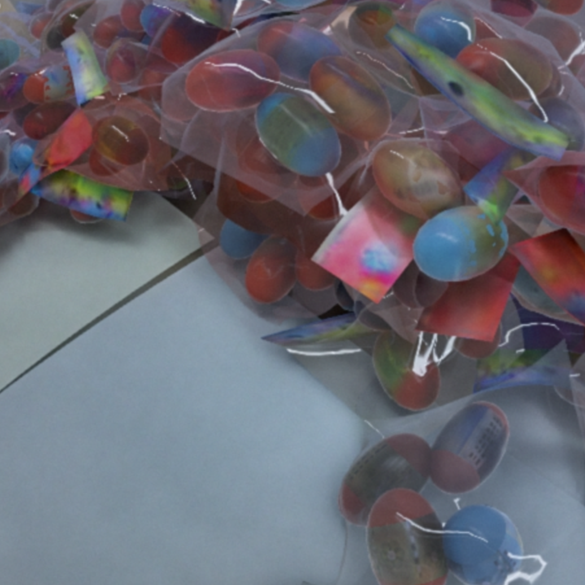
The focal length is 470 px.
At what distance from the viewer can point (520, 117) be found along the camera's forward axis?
153 millimetres

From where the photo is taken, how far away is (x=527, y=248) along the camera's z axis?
0.551 ft

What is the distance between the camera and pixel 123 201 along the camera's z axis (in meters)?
0.287

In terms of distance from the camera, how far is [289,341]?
0.761 ft

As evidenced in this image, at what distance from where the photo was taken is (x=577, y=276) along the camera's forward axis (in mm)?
165

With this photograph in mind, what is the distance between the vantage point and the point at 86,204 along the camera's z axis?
0.957ft

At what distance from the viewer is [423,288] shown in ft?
0.603

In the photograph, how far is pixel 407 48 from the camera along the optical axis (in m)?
0.171

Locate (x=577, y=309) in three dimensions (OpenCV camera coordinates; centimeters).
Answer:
(11.1, 0.5, 16.0)

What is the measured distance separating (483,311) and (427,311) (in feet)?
0.077

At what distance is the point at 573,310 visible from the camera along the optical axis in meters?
0.160

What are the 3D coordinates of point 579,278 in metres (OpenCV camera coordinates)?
(0.114, -0.008, 0.165)

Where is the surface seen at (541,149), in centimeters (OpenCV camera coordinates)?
(8.4, -5.1, 14.2)
